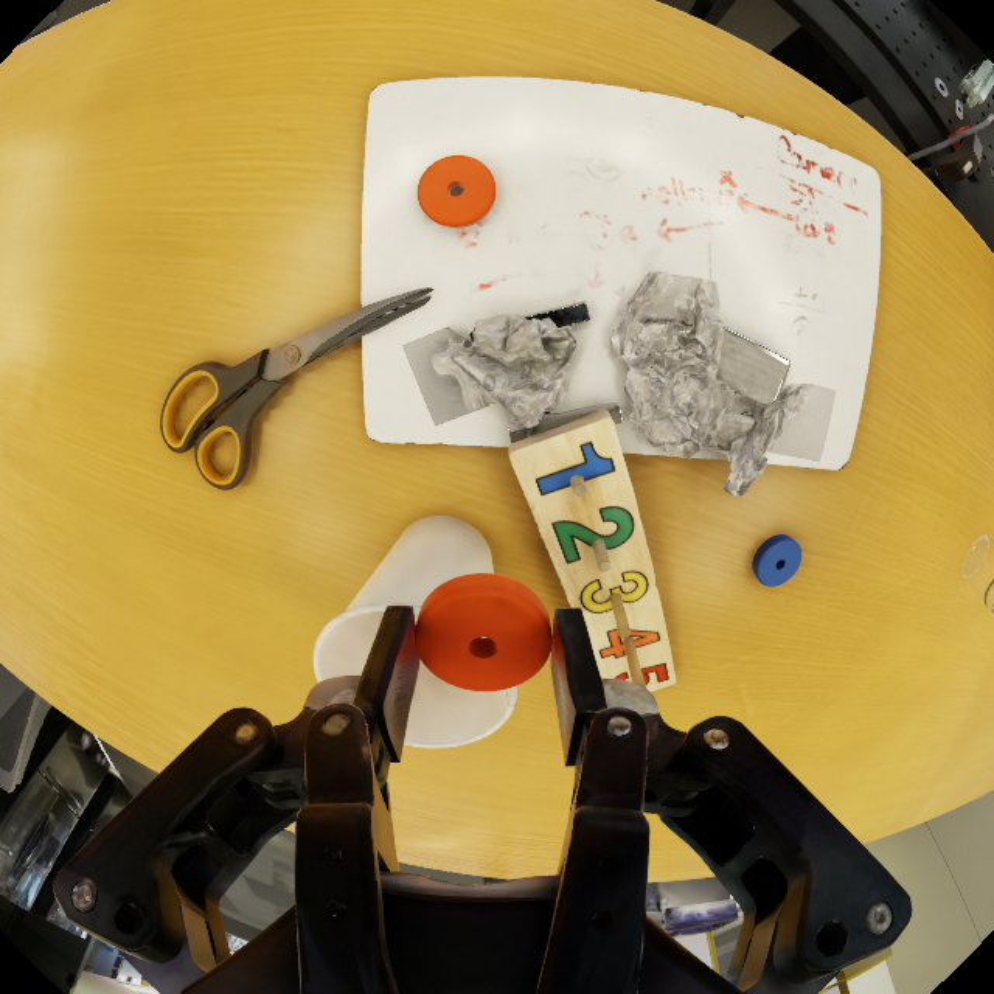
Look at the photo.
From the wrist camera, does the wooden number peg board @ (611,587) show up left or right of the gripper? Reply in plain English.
To bring the tool in line with the wooden number peg board @ (611,587), nudge it right.
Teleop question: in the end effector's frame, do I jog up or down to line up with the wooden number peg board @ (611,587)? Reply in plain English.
To aim directly at the wooden number peg board @ (611,587), the end effector must shift, in its own frame, down.
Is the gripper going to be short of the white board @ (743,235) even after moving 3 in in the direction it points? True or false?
True.
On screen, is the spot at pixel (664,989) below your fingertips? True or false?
True.
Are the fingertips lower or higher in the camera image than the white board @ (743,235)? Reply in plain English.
The fingertips are lower in the camera image.
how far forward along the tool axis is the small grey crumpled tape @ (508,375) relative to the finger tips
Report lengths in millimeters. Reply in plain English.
The remaining forward travel before the fingers are even with the small grey crumpled tape @ (508,375) is 119 mm.
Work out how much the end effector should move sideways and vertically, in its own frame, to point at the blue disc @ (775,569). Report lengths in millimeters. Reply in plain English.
To center the blue disc @ (775,569) on the tool axis, the gripper moves 191 mm right and 65 mm down.
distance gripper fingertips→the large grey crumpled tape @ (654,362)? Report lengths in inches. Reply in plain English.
Distance from the claw tips to the large grey crumpled tape @ (654,362) is estimated at 6.4 in.
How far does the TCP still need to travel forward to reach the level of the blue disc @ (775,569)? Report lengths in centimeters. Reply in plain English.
Along the tool axis, the blue disc @ (775,569) sits beyond the tool tip by 12.6 cm.
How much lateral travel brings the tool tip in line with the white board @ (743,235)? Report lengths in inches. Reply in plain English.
The TCP must translate sideways to align with the white board @ (743,235), by 5.2 in right.
